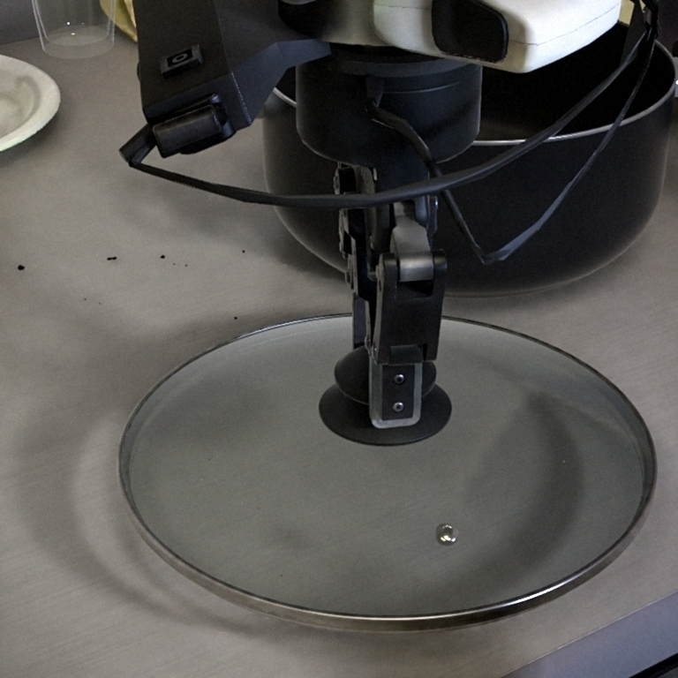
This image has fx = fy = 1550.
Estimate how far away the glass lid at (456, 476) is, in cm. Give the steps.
True span ≈ 24.2 cm
Edges: (116, 466), (656, 482)
Apparent span = √((656 - 116)² + (482 - 466)²) = 540 px
Distance = focal length · true span / apparent span = 1550 · 24.2 / 540 = 69.5 cm
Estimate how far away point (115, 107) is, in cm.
112.7
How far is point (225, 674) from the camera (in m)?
0.62
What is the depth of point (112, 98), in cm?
114.2
